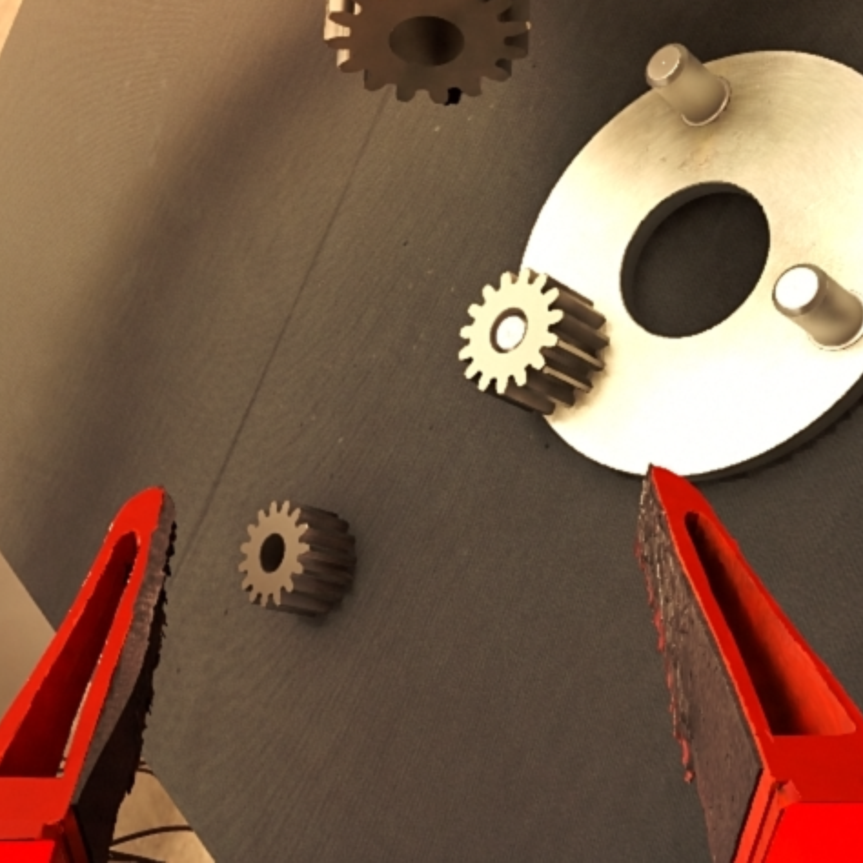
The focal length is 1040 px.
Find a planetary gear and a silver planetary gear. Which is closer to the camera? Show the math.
Planetary gear: pixel (288, 581), depth ≈ 39.0 cm
Silver planetary gear: pixel (532, 383), depth ≈ 32.3 cm
Depths: 32.3 < 39.0
Closer: silver planetary gear
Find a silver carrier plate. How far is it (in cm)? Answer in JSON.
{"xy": [827, 270], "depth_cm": 28.8}
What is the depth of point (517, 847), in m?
0.32
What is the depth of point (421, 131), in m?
0.45
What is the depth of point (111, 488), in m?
0.56
